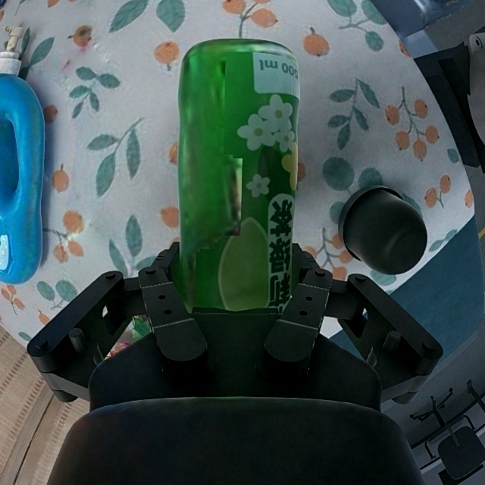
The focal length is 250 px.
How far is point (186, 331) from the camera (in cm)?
6.3
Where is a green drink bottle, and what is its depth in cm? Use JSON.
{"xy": [217, 125], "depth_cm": 9.8}
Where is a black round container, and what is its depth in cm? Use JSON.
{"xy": [391, 238], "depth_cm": 18.3}
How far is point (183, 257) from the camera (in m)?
0.117
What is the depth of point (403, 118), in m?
0.205
